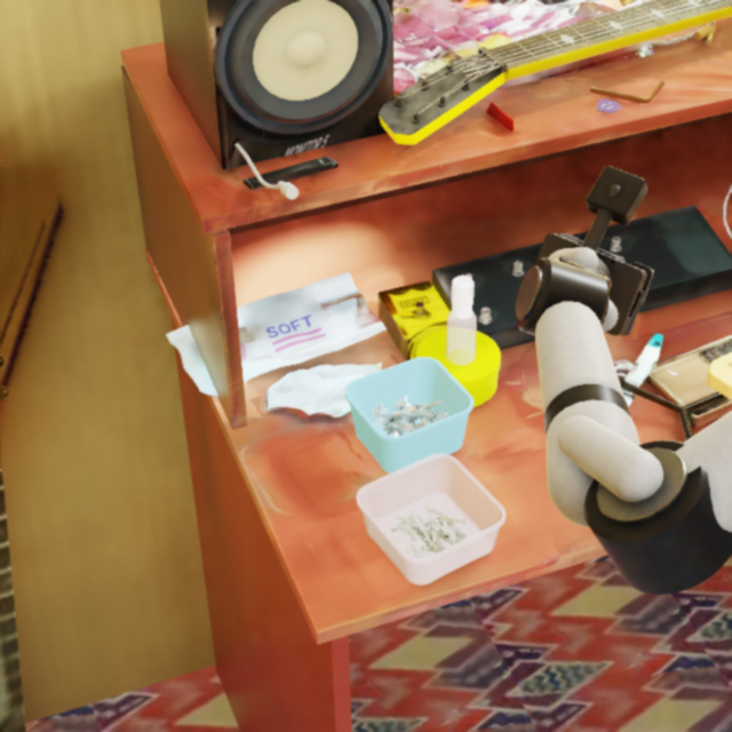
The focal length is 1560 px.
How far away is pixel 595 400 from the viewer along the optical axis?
1.13m

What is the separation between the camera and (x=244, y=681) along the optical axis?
2.17 metres

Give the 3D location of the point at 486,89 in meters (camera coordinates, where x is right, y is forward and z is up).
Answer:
(0.120, 1.546, 0.274)

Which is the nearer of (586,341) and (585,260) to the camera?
(586,341)

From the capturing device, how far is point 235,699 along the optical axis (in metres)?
2.31

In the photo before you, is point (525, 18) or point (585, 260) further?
point (525, 18)

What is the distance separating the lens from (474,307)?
173.0cm

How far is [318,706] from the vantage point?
1.68 meters

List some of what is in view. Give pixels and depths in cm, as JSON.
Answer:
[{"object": "white soft packet", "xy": [291, 327], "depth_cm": 172.6}, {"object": "yellow electric guitar", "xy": [501, 62], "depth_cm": 154.2}]

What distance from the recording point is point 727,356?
1500mm

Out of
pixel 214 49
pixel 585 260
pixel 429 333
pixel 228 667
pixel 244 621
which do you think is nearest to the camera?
pixel 585 260

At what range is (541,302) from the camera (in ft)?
4.11

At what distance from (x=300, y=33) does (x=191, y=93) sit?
0.544 feet

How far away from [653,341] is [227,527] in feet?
1.97

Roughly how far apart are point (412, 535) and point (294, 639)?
282 mm

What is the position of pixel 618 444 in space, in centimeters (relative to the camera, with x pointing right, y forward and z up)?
(16.8, 103.7, -5.2)

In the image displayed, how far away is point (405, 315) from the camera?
1723 millimetres

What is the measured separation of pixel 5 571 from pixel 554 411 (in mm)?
808
